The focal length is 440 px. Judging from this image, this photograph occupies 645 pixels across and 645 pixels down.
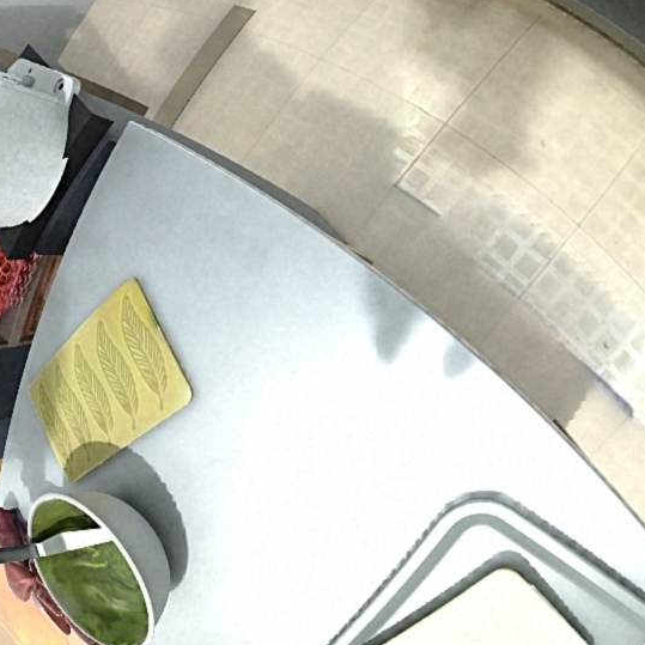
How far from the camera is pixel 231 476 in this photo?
0.312 metres

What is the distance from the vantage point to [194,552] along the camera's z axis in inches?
12.92

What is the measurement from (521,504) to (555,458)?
38 millimetres

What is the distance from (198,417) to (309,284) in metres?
0.133

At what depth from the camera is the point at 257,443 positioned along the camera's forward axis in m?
0.304

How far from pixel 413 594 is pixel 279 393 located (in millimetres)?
176

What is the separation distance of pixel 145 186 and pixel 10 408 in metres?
0.478

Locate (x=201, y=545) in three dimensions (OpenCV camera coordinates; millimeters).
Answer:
(-104, 185, 325)

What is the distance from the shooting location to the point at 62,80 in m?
0.333

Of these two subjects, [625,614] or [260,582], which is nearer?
[625,614]

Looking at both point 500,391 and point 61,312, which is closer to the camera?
point 500,391

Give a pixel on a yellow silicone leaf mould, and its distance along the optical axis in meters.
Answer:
(123, 358), 0.339 meters

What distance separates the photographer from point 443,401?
0.860 ft

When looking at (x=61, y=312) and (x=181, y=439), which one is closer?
(x=181, y=439)

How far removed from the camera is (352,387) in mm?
281

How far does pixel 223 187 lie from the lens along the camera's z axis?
0.308 meters

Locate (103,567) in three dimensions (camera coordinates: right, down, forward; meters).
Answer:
(-0.226, 0.238, 0.353)

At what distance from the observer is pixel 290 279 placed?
0.962ft
